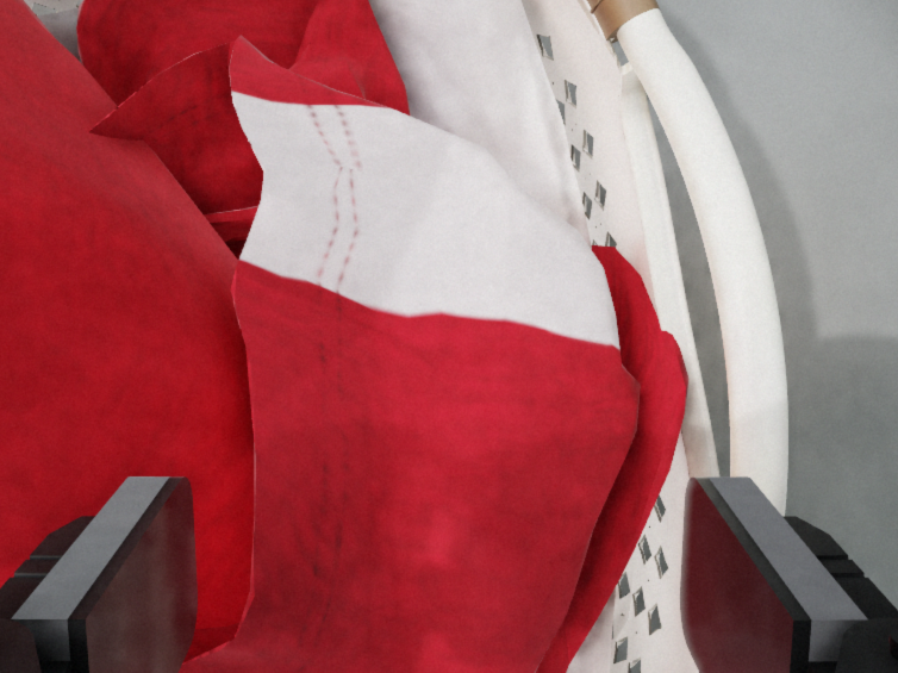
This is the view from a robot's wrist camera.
Operator: Shift the hand to face point (773, 206): how much over and up or down (mm)?
Robot: Move 105 mm to the right and 21 mm up.
Operator: Along the gripper's pointing direction, how far is the fingertip plane from point (773, 206) (mm)?
Robot: Point (773, 206) is 199 mm ahead.
